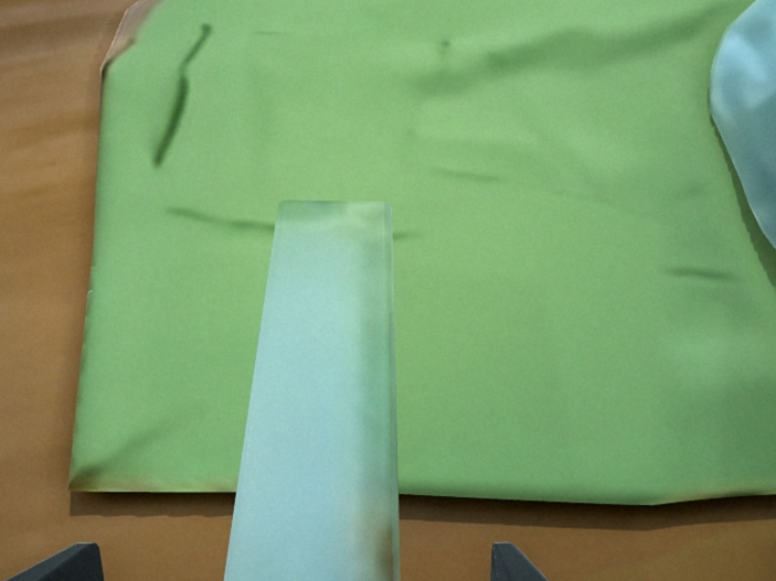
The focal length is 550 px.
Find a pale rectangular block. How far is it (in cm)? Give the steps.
Pixel: (297, 508)
Opposite edges: (245, 436), (397, 436)
Size in the image = 397 - 245 = 152 px
Actual size ≈ 3.1 cm
Distance from the camera = focal length · actual size / size in the image = 550 · 3.1 / 152 = 11.2 cm
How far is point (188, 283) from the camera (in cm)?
16.0
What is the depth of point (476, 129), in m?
0.19
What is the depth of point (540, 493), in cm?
12.9
